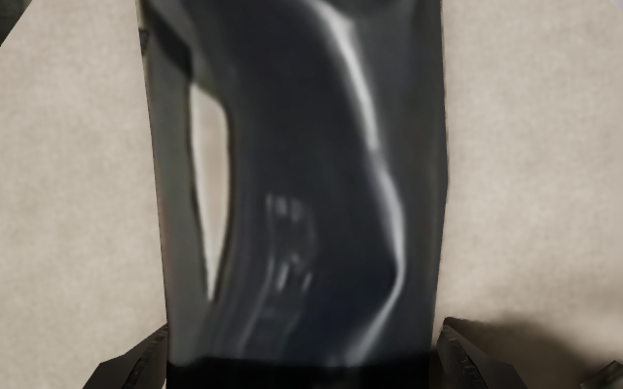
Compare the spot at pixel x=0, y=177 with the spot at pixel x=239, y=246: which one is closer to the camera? spot at pixel x=239, y=246
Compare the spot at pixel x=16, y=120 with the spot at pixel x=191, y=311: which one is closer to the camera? spot at pixel x=191, y=311
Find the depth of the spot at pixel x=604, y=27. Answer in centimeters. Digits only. 17.5
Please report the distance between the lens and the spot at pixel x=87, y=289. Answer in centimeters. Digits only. 18.2
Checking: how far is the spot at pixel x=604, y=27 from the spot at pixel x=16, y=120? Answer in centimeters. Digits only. 22.9
